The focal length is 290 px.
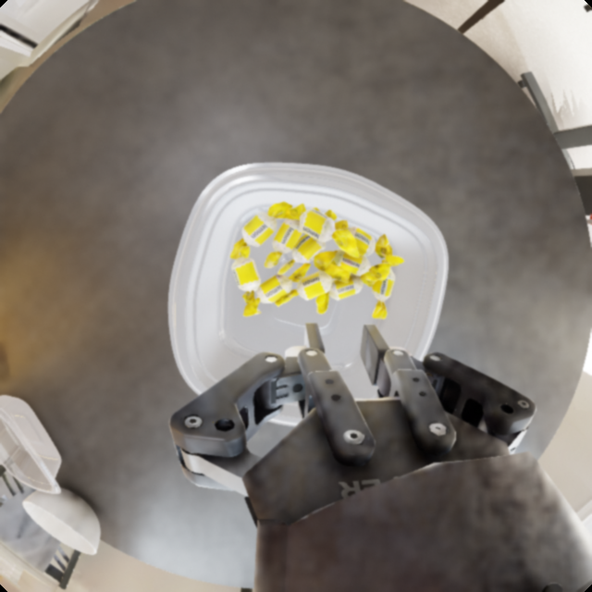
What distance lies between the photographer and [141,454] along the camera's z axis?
274 mm

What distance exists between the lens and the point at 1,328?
223 millimetres

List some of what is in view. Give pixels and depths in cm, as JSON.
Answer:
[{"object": "empty clear lunch box", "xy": [31, 453], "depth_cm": 21.0}, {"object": "white bowl", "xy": [58, 511], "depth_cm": 24.3}, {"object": "sweet", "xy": [356, 285], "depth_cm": 20.8}]

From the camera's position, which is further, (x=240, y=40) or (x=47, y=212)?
(x=47, y=212)

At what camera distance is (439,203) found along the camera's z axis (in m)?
0.208

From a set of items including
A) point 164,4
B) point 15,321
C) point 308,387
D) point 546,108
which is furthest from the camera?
point 546,108

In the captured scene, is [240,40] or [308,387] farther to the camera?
[240,40]

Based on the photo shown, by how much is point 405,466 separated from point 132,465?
14.48 inches

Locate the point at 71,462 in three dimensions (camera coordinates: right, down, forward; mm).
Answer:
(-341, 253, 285)

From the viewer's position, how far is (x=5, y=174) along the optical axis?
174 mm

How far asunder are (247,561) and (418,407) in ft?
1.853

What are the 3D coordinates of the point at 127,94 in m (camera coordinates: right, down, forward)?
(-0.144, -0.172, 0.170)

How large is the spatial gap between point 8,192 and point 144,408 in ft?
0.937

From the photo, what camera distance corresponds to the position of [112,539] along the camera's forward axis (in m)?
0.363

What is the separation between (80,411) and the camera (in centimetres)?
25.6

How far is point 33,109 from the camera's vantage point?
15.9 cm

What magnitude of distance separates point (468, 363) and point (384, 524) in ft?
0.919

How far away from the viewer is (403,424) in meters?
0.081
